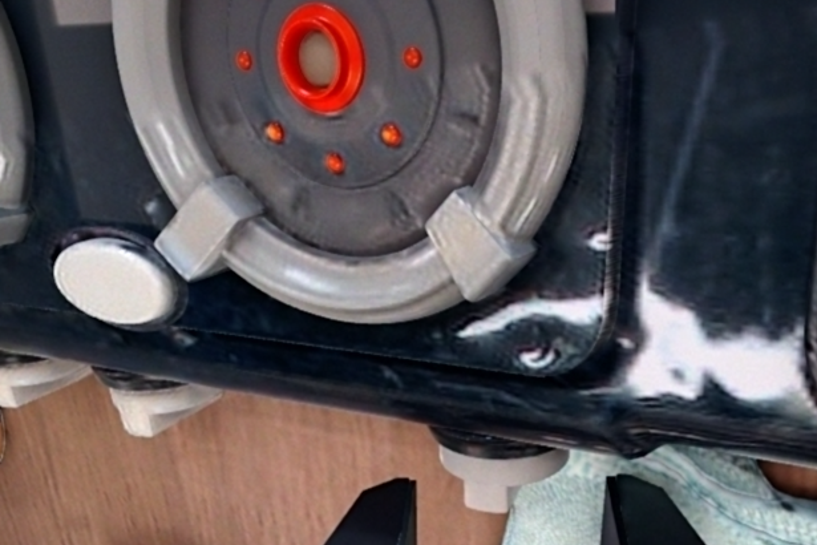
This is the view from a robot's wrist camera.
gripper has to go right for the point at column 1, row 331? No
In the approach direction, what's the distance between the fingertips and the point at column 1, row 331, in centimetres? Approximately 3.1 centimetres
